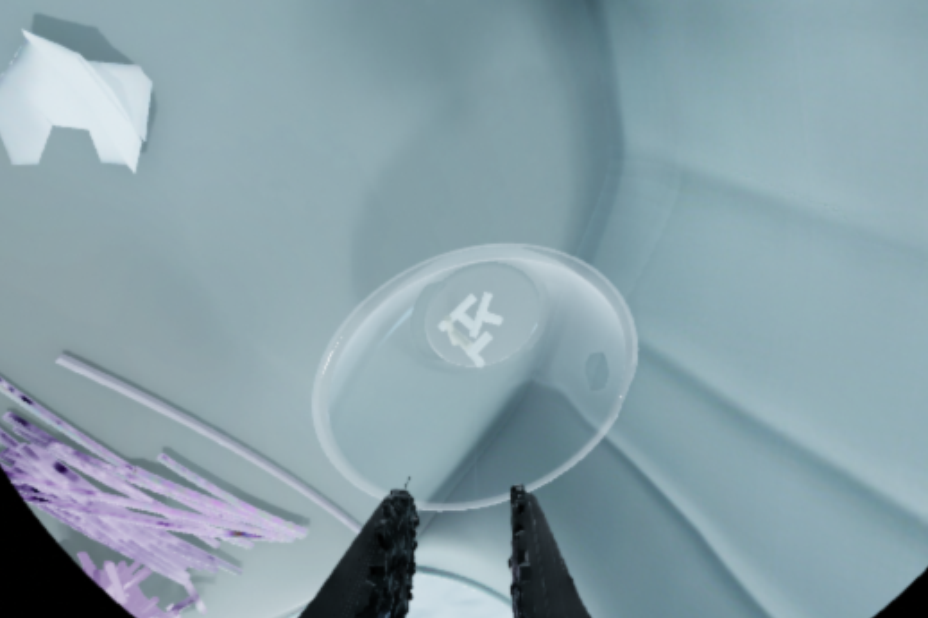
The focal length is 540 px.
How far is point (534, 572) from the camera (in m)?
0.084
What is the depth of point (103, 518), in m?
0.213
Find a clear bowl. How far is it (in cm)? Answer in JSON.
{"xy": [373, 378], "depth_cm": 19.4}
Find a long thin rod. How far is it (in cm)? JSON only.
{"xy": [233, 446], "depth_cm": 21.6}
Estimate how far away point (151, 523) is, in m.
0.217
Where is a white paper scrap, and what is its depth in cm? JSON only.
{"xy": [58, 77], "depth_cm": 13.4}
